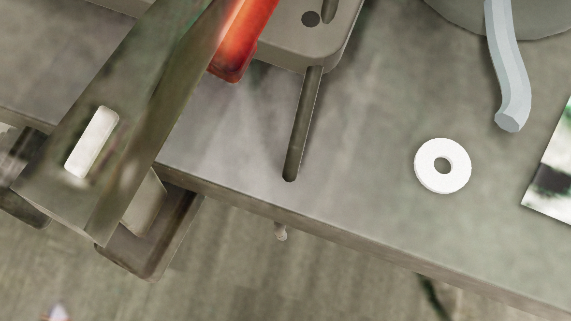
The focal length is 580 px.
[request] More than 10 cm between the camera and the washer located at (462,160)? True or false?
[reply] true
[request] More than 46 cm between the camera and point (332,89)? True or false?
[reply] false
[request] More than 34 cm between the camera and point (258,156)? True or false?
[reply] false
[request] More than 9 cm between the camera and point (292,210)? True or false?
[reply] true
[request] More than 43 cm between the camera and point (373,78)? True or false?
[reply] false
